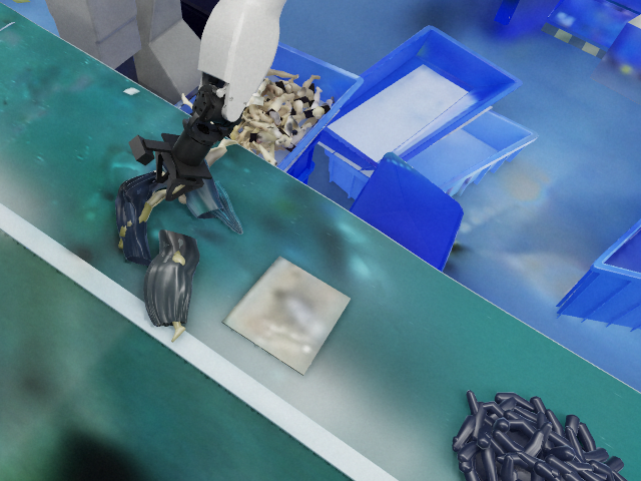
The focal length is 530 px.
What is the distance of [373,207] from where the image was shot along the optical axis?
147.1 cm

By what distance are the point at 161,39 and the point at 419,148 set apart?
0.925m

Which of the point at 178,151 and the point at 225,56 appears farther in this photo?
the point at 178,151

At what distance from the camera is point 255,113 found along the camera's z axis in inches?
61.66

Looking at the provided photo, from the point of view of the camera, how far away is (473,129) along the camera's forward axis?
2.270 m

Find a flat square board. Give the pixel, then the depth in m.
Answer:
(304, 306), 0.970 m

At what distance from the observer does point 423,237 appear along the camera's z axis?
144.3 centimetres

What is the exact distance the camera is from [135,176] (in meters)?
1.024

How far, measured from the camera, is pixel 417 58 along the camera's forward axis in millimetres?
2255

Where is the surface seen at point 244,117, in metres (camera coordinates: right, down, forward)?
(-0.226, -0.367, 1.568)

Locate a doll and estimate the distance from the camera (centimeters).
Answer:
(130,214), 96.5 centimeters

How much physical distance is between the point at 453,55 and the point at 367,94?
39.5 centimetres

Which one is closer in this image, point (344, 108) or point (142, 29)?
point (142, 29)

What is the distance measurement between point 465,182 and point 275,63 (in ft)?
2.798

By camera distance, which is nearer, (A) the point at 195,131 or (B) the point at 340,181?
(A) the point at 195,131

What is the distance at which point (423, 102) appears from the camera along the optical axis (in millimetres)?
2121

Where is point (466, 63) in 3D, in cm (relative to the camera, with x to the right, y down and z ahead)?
(58.8, -71.3, 214.2)

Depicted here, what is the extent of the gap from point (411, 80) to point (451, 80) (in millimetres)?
177

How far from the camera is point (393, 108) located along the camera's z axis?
2.082 metres
